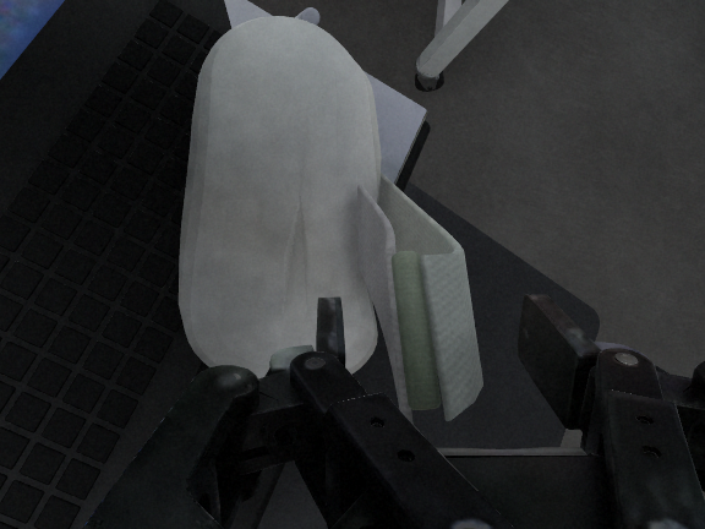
Between the surface at (74, 25) and the white vr headset at (280, 243), the one closer to the camera is the white vr headset at (280, 243).
The surface at (656, 161) is at a depth of 178.4 centimeters.
Of the pair the surface at (637, 360) and the surface at (360, 175), the one farther out is the surface at (360, 175).
The surface at (74, 25) and the white vr headset at (280, 243) sit about 20.4 centimeters from each other.
